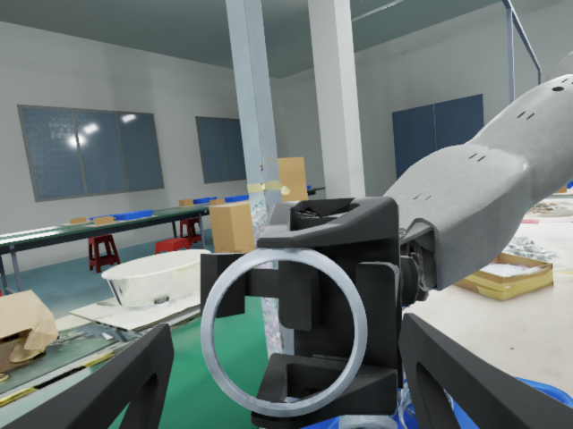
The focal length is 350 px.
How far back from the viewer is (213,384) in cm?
54.5

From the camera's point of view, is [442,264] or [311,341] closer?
[311,341]

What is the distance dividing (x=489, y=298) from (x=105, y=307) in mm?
950

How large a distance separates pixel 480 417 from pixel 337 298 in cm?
13.9

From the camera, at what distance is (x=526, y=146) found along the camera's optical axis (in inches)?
12.91

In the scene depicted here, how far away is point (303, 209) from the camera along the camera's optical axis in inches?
7.52

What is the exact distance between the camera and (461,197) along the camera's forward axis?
29.6cm

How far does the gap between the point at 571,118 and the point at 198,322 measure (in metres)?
0.749

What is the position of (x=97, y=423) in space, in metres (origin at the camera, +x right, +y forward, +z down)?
(-0.039, 0.071, 0.043)

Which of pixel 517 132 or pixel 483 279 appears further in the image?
pixel 483 279

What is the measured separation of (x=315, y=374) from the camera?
0.174 metres

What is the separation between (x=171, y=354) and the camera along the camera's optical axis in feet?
0.372

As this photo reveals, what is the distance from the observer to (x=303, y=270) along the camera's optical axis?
7.66 inches

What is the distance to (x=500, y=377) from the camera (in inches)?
2.82

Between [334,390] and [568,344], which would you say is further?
[568,344]

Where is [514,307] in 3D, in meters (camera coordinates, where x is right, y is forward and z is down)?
(0.452, 0.688, 0.186)

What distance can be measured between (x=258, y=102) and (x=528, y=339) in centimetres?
57.1

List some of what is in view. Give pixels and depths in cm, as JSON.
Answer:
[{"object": "grey metal post", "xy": [250, 54], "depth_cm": 39.2}, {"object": "grey ring", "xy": [357, 357], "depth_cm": 11.8}, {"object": "yellow cardboard box", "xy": [487, 286], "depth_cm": 75.5}]
